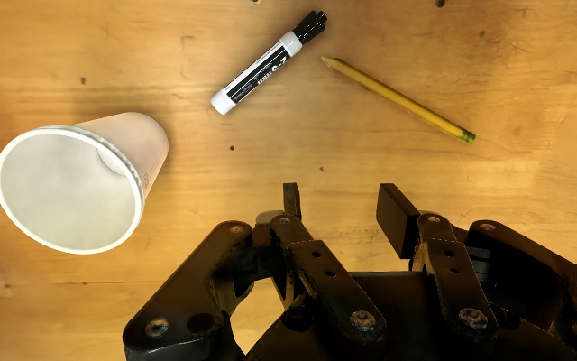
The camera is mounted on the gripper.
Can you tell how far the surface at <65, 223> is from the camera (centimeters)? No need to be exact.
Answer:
25 cm
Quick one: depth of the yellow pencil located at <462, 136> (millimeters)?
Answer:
329 mm
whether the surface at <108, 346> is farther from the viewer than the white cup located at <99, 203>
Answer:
Yes
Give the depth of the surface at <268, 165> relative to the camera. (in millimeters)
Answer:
337 mm
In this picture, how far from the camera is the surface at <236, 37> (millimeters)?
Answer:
288 mm
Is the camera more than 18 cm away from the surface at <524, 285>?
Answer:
No
